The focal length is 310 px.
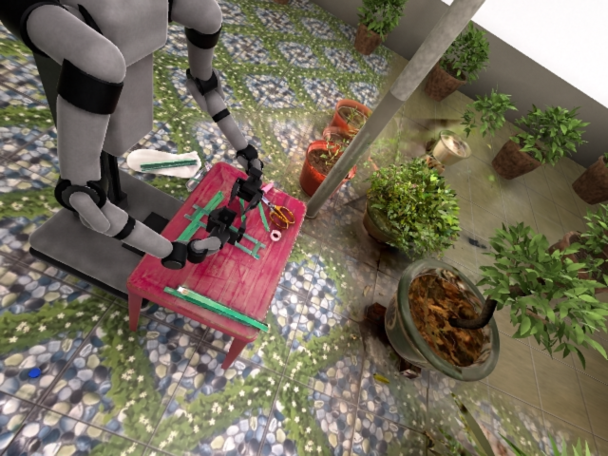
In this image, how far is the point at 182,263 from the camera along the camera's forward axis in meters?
0.850

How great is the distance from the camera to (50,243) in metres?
1.145

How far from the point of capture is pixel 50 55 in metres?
0.521

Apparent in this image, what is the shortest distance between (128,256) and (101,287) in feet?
0.530

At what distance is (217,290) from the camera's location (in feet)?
3.267

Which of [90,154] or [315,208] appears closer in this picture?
[90,154]

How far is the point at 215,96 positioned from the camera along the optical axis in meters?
1.046

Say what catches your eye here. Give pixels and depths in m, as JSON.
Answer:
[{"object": "grey pole", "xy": [378, 120], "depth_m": 1.378}, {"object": "long green strip", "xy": [234, 313], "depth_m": 0.965}, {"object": "white cloth", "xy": [146, 154], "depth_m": 1.703}, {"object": "yellow handled scissors", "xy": [269, 203], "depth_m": 1.247}]

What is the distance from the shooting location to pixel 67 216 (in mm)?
1217

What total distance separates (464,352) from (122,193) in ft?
5.472

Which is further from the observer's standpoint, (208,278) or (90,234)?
(90,234)

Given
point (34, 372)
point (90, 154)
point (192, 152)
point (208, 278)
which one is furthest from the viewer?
point (192, 152)

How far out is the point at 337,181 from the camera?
169.5 centimetres

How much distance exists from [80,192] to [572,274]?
1497 mm

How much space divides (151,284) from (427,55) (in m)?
1.235

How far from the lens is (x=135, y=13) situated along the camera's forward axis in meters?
0.605

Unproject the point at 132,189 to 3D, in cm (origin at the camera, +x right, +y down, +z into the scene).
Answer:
(-76.1, -17.1, 138.1)

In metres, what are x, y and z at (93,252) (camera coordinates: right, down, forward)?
(-0.800, 0.092, 1.183)
